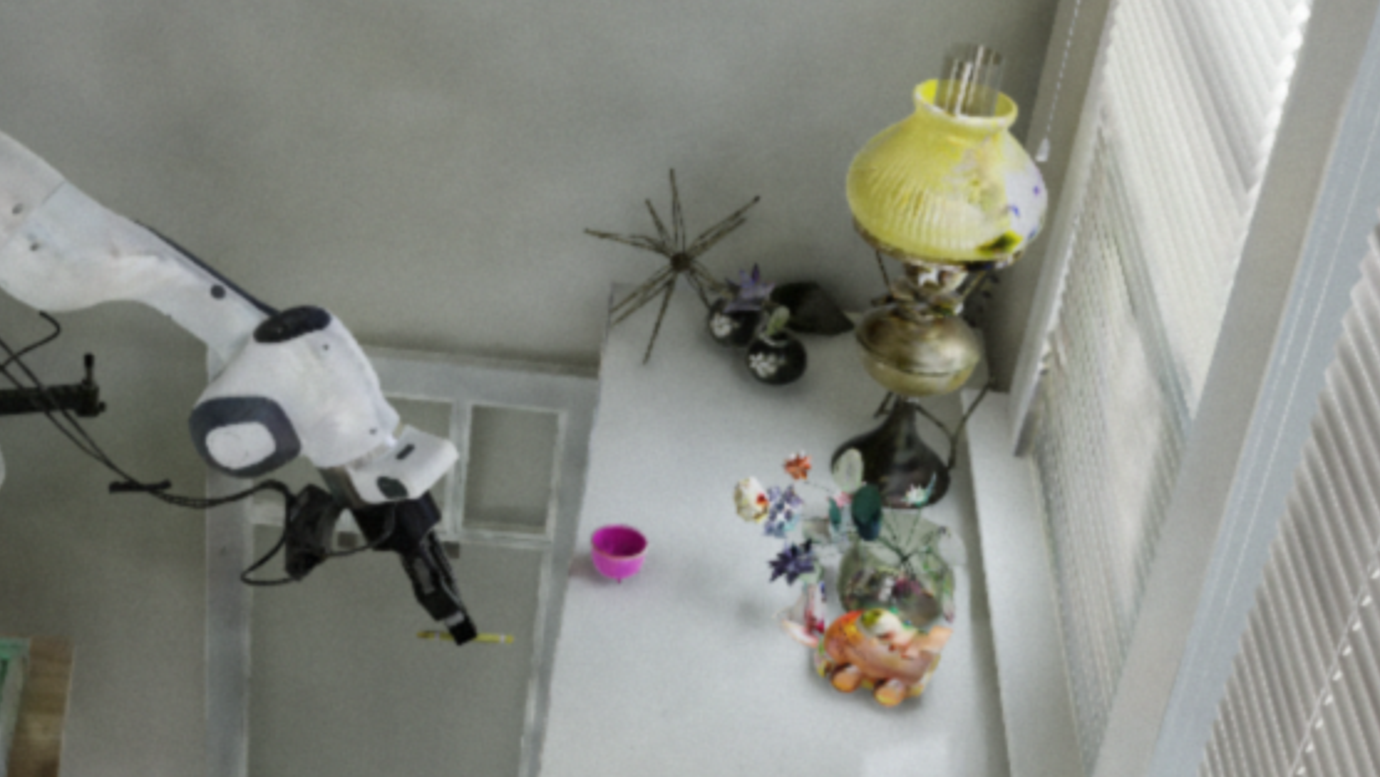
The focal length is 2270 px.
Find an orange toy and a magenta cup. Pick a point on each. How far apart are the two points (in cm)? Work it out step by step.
Orange toy: at (897, 654), depth ≈ 214.2 cm
Magenta cup: at (624, 559), depth ≈ 223.5 cm
Gap in the image plane ≈ 27.3 cm
Depth gap = 223.5 − 214.2 = 9.3 cm
Total distance = √(gap in the image plane² + depth gap²) = √(27.3² + 9.3²) = 28.8 cm
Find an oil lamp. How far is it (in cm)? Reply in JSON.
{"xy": [949, 177], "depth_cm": 220.7}
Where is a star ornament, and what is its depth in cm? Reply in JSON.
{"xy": [676, 261], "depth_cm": 260.7}
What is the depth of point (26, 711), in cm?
254.2
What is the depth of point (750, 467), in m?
2.46
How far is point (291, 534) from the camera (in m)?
2.06
